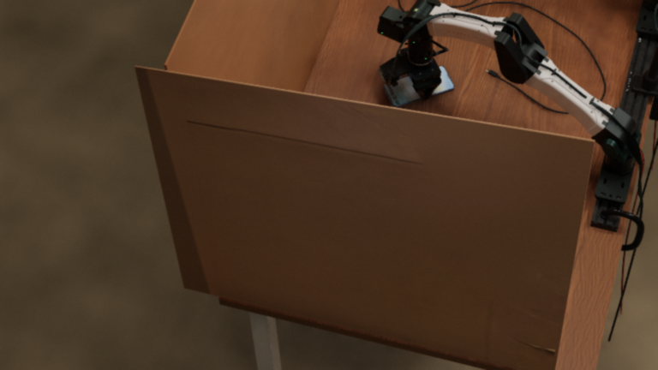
farthest of the spot at pixel (x=329, y=158) and the spot at pixel (x=285, y=60) = spot at pixel (x=285, y=60)
the spot at pixel (x=612, y=97) distance from viewpoint (centimetres) = 341
Euclidean distance the spot at pixel (x=550, y=51) to the spot at pixel (x=612, y=97) (centimetres) = 19
more distant of the spot at pixel (x=415, y=136) / the spot at pixel (x=550, y=51) = spot at pixel (x=550, y=51)
3D distance between the spot at pixel (x=285, y=60) and the spot at pixel (x=329, y=158) (centimetres) = 76
the spot at pixel (x=104, y=110) camera range (centimetres) = 437
